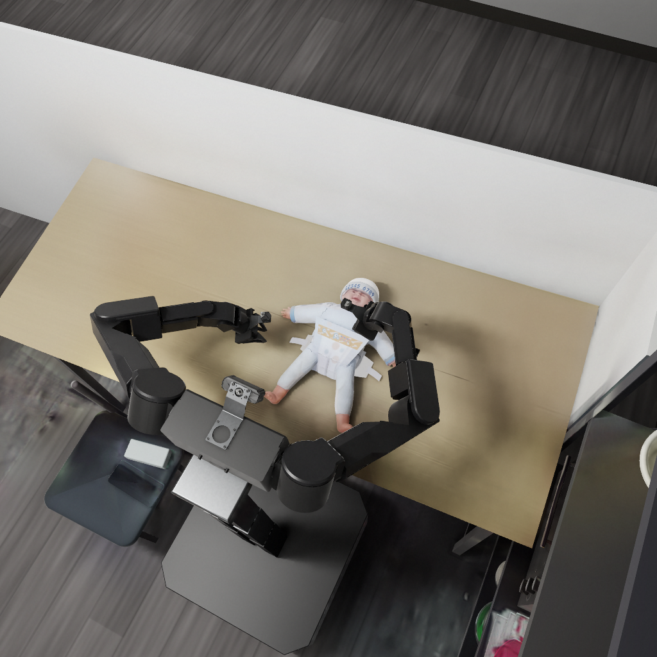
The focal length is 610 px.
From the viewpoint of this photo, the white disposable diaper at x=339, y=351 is 1.90m away.
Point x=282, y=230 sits 2.22m from the camera.
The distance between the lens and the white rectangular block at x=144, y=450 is 2.18m.
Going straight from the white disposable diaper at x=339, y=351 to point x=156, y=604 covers 1.31m.
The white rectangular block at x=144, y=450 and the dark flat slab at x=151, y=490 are 0.15m apart.
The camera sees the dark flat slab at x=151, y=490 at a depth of 2.16m.
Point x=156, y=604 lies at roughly 2.36m from the camera.
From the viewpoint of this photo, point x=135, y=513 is 2.13m away.
